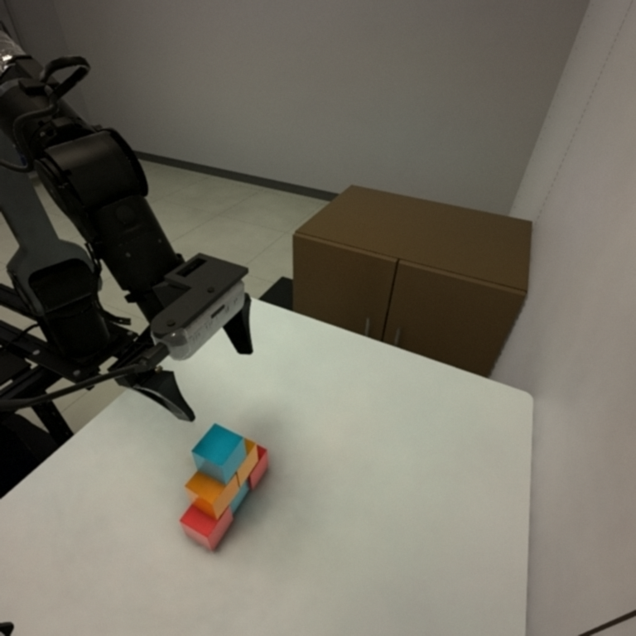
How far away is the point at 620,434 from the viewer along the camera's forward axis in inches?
12.88

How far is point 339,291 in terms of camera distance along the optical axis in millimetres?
1201

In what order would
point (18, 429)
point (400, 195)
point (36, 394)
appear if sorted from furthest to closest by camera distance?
point (400, 195), point (18, 429), point (36, 394)

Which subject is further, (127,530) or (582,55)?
(582,55)

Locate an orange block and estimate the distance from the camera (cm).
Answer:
[253, 453], 44.7 cm

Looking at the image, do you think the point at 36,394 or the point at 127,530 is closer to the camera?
the point at 127,530

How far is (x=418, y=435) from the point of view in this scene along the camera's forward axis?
21.78 inches

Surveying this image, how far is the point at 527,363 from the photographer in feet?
2.393

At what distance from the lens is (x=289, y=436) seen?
544mm

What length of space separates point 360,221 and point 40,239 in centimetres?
92.7

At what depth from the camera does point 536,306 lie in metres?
0.820

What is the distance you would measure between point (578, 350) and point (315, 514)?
1.314ft

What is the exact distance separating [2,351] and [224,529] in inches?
20.78

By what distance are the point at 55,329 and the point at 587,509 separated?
2.278 feet

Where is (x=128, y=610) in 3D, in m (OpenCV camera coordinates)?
(-0.193, 0.298, 0.380)

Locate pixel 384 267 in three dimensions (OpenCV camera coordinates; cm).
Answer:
(19.3, -14.5, 107.9)

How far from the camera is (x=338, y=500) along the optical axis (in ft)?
1.555

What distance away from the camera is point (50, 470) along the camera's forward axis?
0.490 meters
